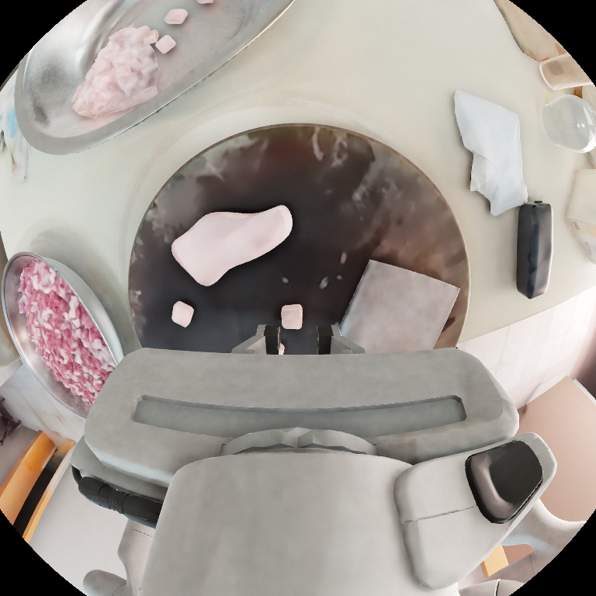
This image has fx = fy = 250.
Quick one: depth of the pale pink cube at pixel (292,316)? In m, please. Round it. I'd estimate 0.19 m.
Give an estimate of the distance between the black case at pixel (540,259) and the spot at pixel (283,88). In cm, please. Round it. It comes to 31 cm.
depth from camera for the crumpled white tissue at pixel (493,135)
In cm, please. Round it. I'd estimate 15 cm.
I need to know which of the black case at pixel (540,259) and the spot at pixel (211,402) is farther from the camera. The black case at pixel (540,259), it's more distant.
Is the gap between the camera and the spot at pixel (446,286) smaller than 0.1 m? No.
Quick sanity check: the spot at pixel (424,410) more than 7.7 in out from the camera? No.
